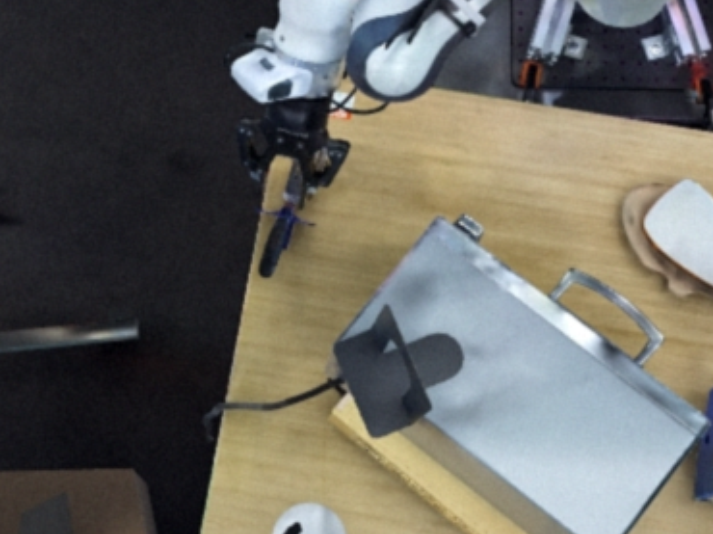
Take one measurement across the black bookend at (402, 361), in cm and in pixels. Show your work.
Actual size ≈ 12.1 cm
Edge pixels: (354, 400), (437, 333)
Size in pixels = sqrt((437 - 354)^2 + (400 - 333)^2) = 107 px
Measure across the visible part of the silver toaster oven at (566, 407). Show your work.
Actual size ≈ 38.2 cm
Edge pixels: (393, 271), (664, 485)
Size in pixels = sqrt((664 - 393)^2 + (485 - 271)^2) = 345 px
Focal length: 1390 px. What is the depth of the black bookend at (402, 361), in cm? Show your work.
Distance = focal length * actual size / size in pixels = 1390 * 12.1 / 107 = 157.2 cm
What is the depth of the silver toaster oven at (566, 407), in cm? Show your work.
Distance = focal length * actual size / size in pixels = 1390 * 38.2 / 345 = 153.9 cm
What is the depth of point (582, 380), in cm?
155.6
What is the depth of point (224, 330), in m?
2.796
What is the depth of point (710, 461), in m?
1.724
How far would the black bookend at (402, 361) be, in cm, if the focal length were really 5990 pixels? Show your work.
Distance = focal length * actual size / size in pixels = 5990 * 12.1 / 107 = 677.4 cm
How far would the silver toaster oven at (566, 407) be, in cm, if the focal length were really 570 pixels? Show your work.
Distance = focal length * actual size / size in pixels = 570 * 38.2 / 345 = 63.1 cm
